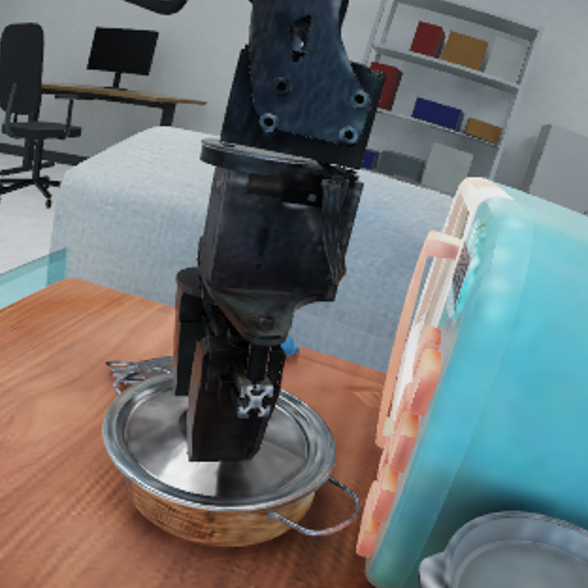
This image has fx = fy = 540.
Check whether the spot at <528, 468> lies at a greater depth than the spot at <142, 434>. Yes or no? -> No
Check which of the spot at <315, 522> and the silver pan near <179, 519> is farther from the camera. Use a full sentence. -> Comparing the silver pan near <179, 519> and the spot at <315, 522>, the more distant object is the spot at <315, 522>.
When you look at this photo, can you tell me which of the two, the spot at <0, 362> or the spot at <262, 504>, is positioned farther away from the camera that took it? Use a full sentence. -> Between the spot at <0, 362> and the spot at <262, 504>, the more distant from the lens is the spot at <0, 362>.
I want to know how far the spot at <276, 304> is from the camera. [cm] No need to be exact. Use a full sentence. -> The camera depth at the spot at <276, 304> is 18 cm.
What's the range from the camera to the spot at <219, 428>? [cm] No need to be exact. Use a full sentence. -> From the lens, the spot at <219, 428> is about 19 cm away.
How far is it from the spot at <262, 504> over to the silver pan near <179, 519>? [cm] No need to be exact. Use a full sentence. -> The spot at <262, 504> and the silver pan near <179, 519> are 4 cm apart.
